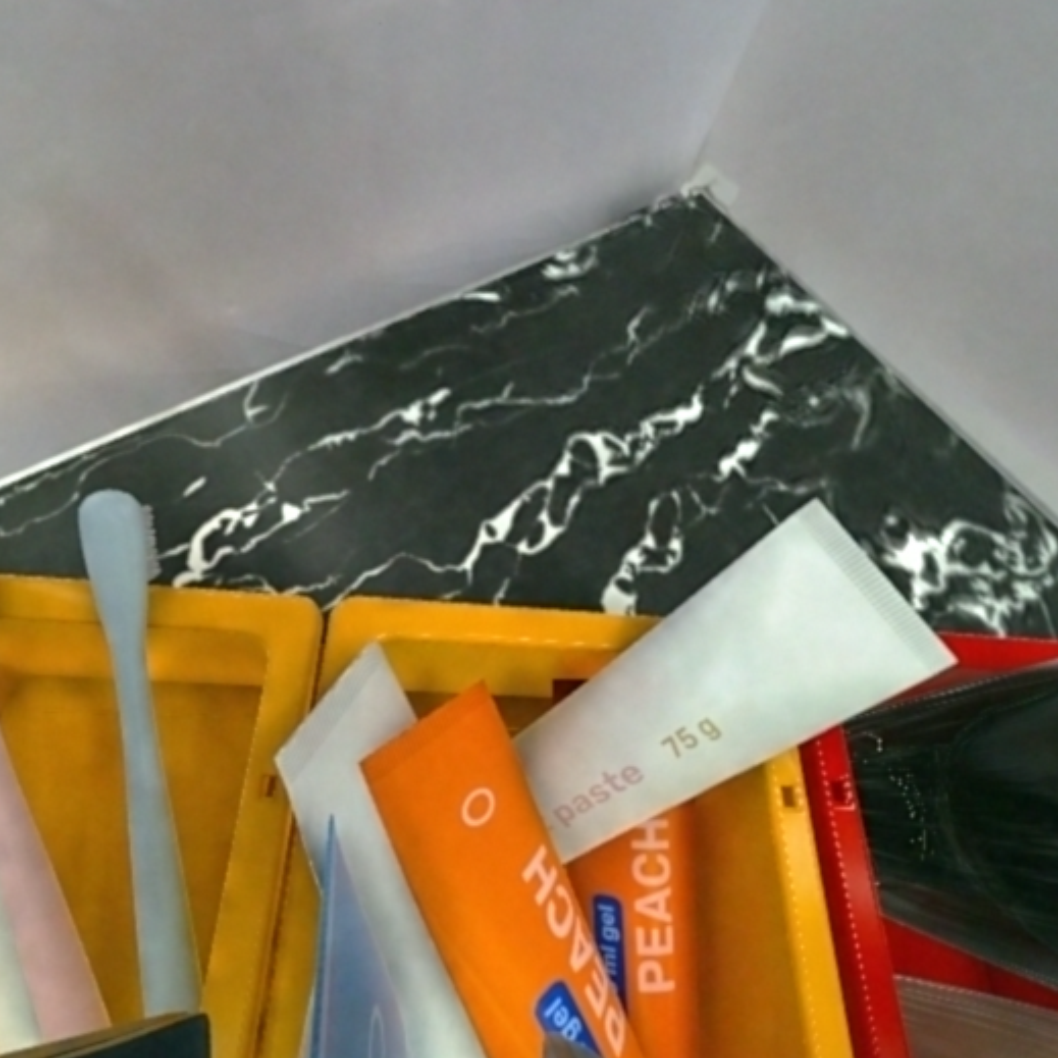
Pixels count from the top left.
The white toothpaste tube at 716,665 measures 41 millimeters across.
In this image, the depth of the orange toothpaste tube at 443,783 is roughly 123 millimeters.
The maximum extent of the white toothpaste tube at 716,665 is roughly 95 millimeters.
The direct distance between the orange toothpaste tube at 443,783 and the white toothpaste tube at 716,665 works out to 65 millimeters.
